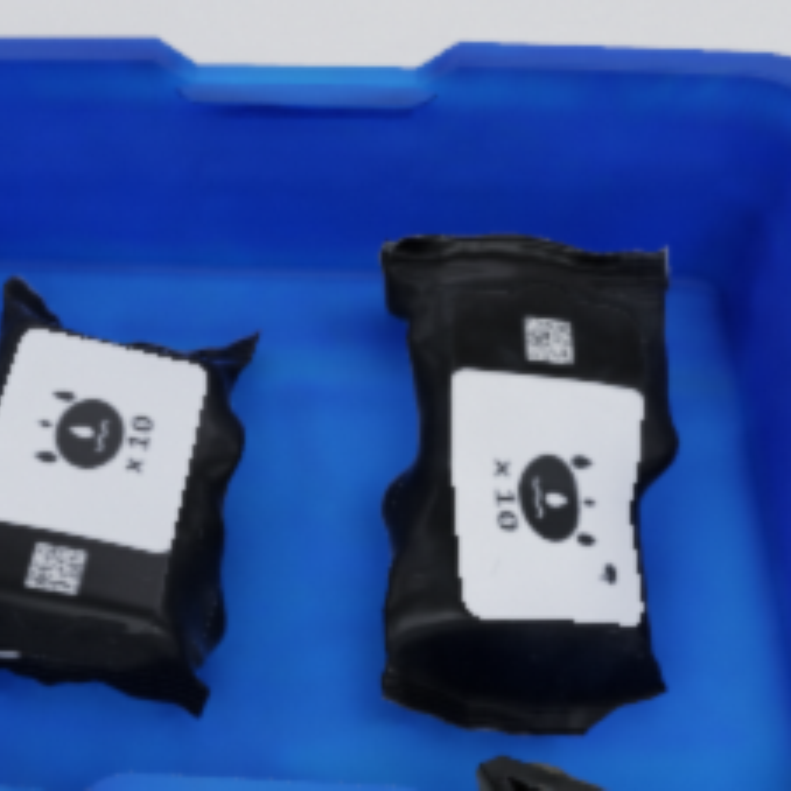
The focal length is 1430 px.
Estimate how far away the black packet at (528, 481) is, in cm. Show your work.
Actual span ≈ 13.4 cm
Opposite edges: (527, 235), (531, 734)
Span in the image = √((531 − 527)² + (734 − 235)²) = 499 px
Distance = focal length × actual span ÷ span in the image = 1430 × 13.4 ÷ 499 = 38.4 cm
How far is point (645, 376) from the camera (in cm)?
39.3
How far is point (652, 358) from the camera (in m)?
0.397
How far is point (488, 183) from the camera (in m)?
0.447
